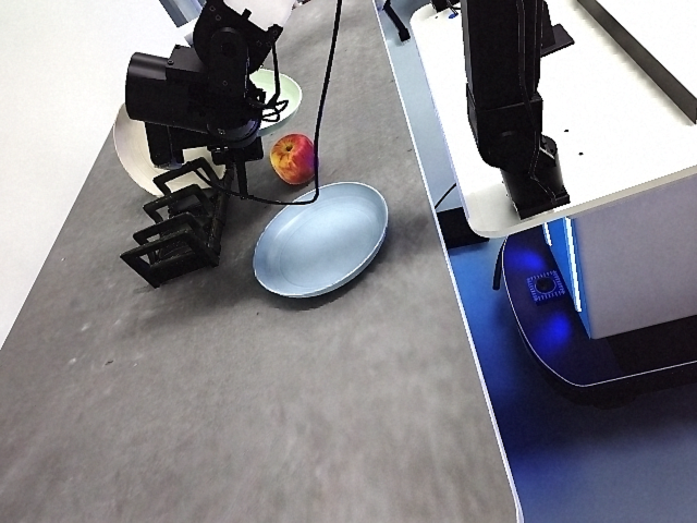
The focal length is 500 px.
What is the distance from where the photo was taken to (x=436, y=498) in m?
0.414

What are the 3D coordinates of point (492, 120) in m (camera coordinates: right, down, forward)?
(0.134, -0.131, 0.465)

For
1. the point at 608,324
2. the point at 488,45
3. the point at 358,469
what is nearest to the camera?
the point at 488,45

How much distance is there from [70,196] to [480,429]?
1068 mm

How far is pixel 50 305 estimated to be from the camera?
0.881m

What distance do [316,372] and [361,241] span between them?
0.604 ft

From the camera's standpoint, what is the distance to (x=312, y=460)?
482 millimetres

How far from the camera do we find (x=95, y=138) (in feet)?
4.226

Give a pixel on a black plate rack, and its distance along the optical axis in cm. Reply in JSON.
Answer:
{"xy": [196, 242], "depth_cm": 71.1}

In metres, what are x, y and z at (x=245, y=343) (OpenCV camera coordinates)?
(-0.128, 0.102, 0.620)

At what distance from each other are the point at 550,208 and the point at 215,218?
49.9cm

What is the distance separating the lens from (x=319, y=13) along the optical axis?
1.258 m

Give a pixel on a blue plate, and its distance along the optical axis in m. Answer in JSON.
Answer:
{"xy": [317, 258], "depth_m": 0.659}

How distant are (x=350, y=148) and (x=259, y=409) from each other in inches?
17.32

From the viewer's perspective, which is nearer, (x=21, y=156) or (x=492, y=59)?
(x=492, y=59)

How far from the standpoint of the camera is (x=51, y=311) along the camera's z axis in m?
0.868

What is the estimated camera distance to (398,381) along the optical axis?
1.633 ft

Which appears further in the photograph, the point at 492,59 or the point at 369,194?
the point at 369,194

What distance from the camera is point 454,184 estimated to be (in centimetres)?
177.0
